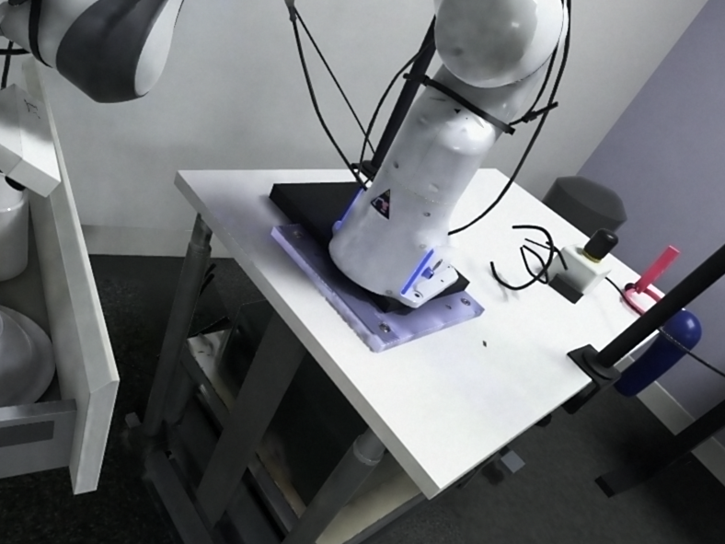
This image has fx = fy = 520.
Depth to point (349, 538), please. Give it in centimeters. 89.1 cm
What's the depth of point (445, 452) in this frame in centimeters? 57.6 cm
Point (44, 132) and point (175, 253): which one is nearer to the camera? Point (44, 132)
